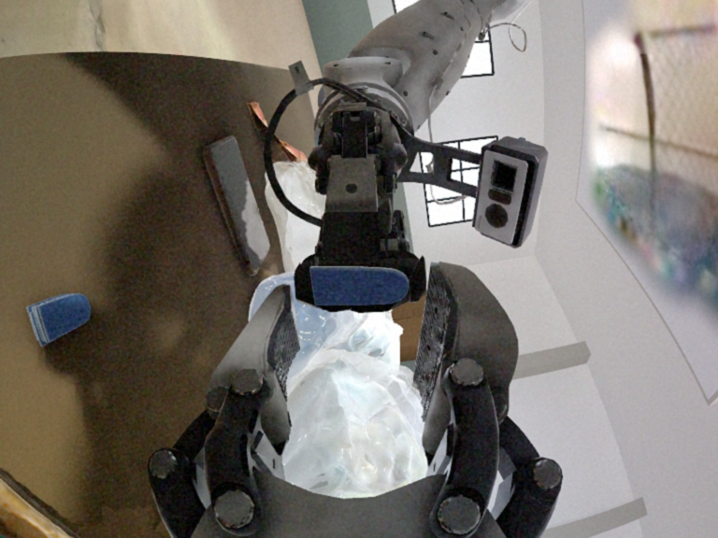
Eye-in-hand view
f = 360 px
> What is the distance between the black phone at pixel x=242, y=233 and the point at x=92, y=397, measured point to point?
about 26.7 centimetres
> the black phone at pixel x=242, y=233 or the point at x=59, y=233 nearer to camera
the point at x=59, y=233
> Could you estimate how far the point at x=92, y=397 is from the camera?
about 16.8 centimetres
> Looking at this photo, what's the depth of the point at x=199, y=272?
about 32.1 centimetres
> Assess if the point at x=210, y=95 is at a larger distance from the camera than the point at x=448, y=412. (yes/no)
yes
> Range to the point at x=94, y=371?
about 17.6 centimetres
